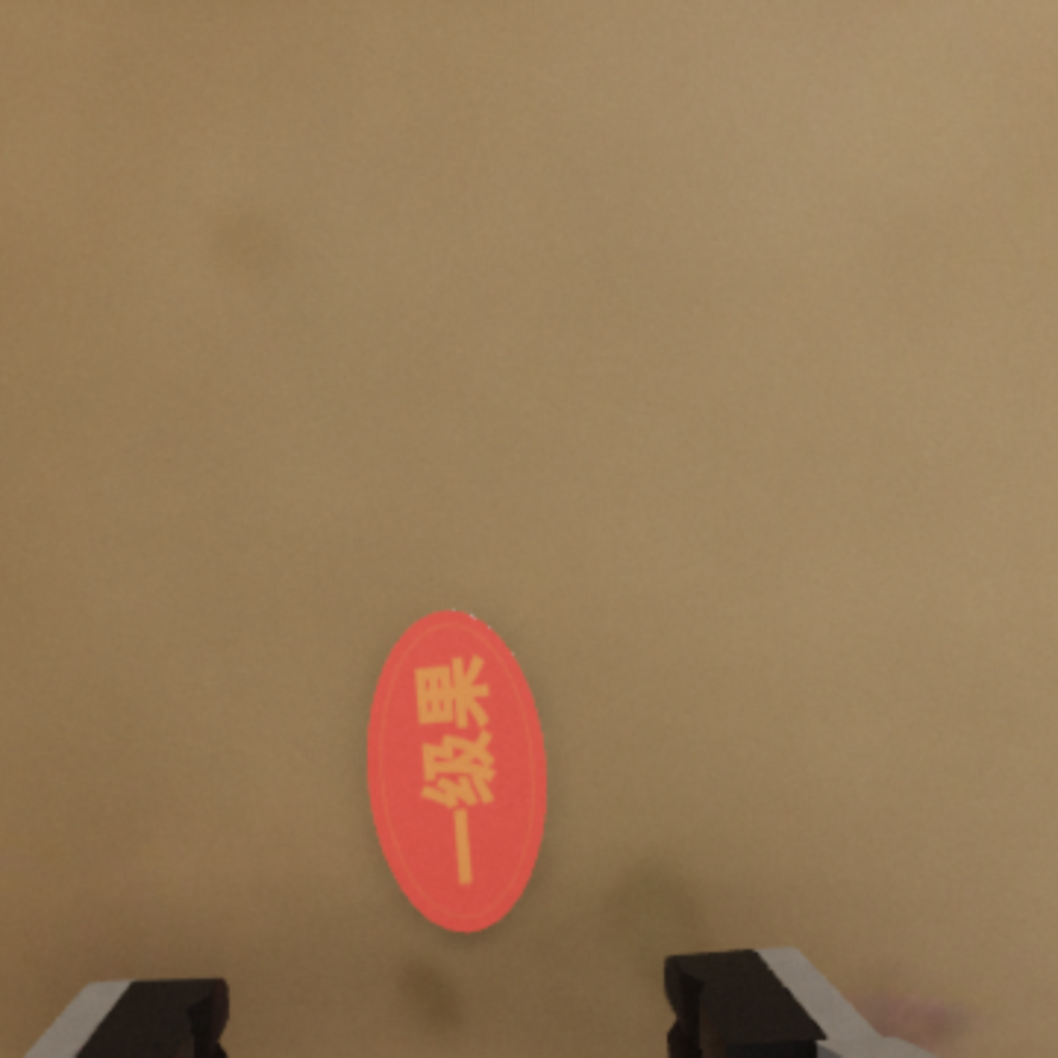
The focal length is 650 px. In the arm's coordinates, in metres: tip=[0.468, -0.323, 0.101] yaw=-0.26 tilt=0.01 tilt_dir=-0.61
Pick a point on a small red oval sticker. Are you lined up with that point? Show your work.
Small red oval sticker: at (448, 709)
Spot straight below the gripper: (444, 853)
Error right in the image ≈ 0.001 m
Error up in the image ≈ 0.026 m
Image right, in the arm's axes = (cos(yaw), sin(yaw)) = (cos(-0.26), sin(-0.26)) = (0.966, -0.257)
Image up, in the arm's axes = (-sin(yaw), cos(yaw)) = (0.257, 0.966)
Move = error right · image right + error up · image up = 0.001 · (0.966, -0.257) + 0.026 · (0.257, 0.966) = (0.008, 0.025) m
Target = tip + move = (0.468, -0.323) + (0.008, 0.025) = (0.476, -0.298) m
Distance to move = √(0.008² + 0.025²) = 0.026 m
Lined up (within 0.02 m)? 0.026 ≥ 0.02, so no
